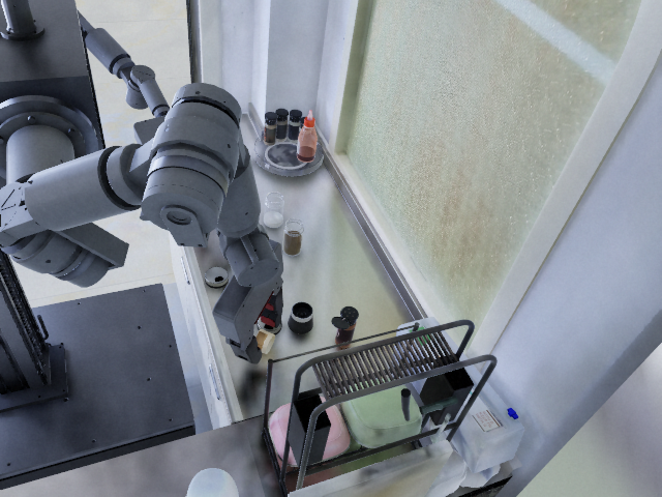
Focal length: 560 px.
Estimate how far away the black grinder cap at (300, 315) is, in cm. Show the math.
Physical size ≈ 7.6 cm
Endpoints: (300, 301), (300, 334)
Size in the image = 334 − 301 = 33 px
Depth = focal length × physical size / size in the image = 560 × 7.6 / 33 = 129.0 cm
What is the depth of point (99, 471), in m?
1.05
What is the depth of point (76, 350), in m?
1.65
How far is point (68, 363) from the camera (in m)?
1.62
